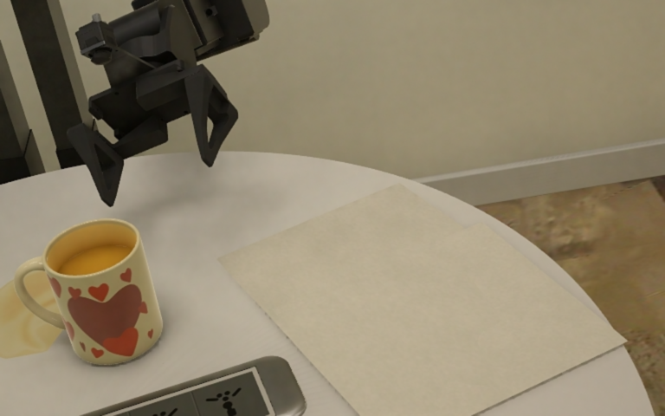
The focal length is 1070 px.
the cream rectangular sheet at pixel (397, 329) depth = 90.0 cm
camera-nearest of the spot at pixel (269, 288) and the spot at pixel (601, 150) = The spot at pixel (269, 288)
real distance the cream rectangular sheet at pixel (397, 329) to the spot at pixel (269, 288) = 13.5 cm
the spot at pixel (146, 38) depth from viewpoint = 100.8 cm
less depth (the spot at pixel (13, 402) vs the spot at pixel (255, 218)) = The spot at pixel (13, 402)
